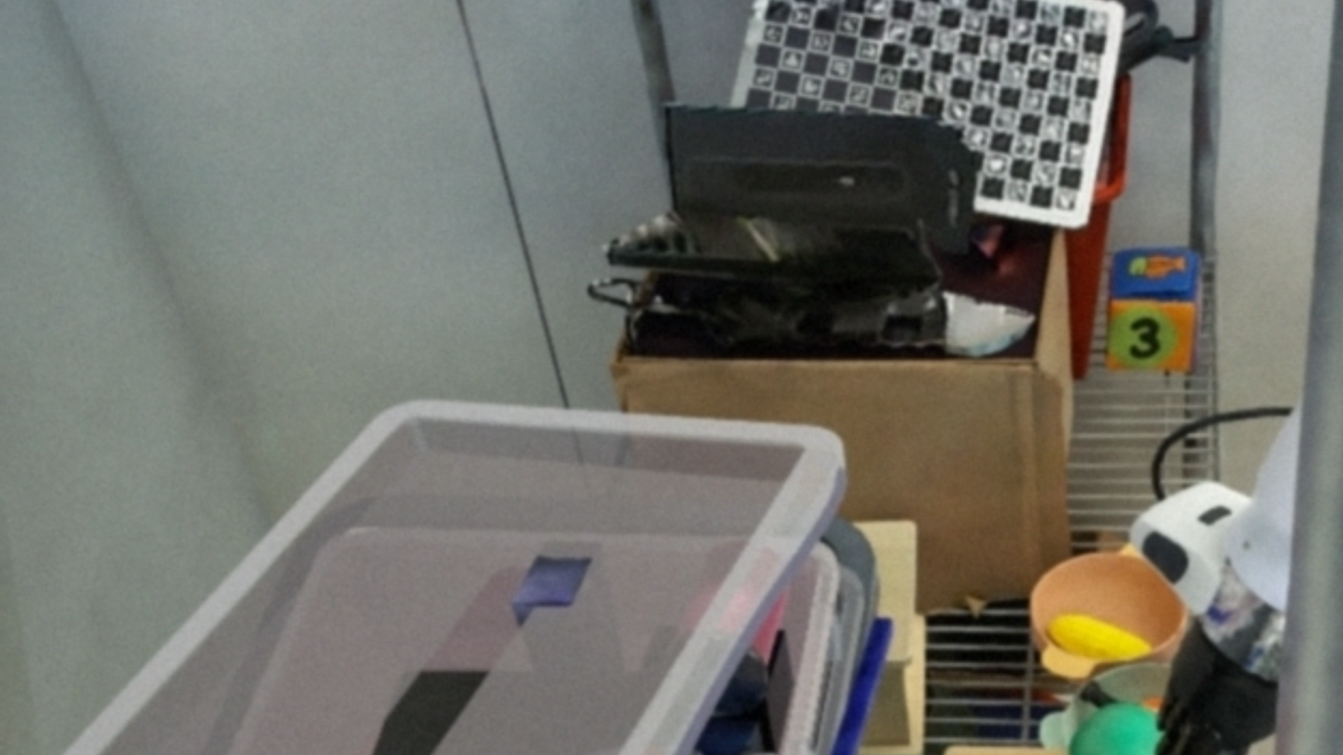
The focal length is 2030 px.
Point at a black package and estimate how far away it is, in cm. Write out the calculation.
Location: (820, 221)
Edges: (671, 191), (973, 207)
Apparent size = sqrt((973 - 671)**2 + (207 - 191)**2) = 302 px
Actual size ~ 23.6 cm
Depth = focal length * actual size / apparent size = 2030 * 23.6 / 302 = 158.6 cm
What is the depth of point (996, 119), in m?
1.64
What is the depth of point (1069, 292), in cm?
173.8
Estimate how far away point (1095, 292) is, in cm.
174.0
